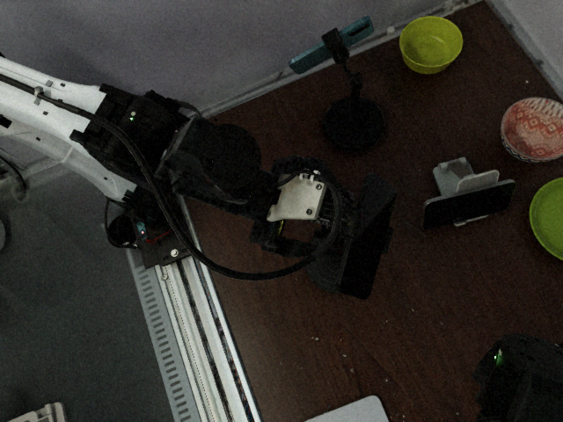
| the yellow green container at (x=420, y=54) width (cm) | 11 |
| nearest to cam (the phone at (x=442, y=214)|the yellow green container at (x=420, y=54)) | phone |
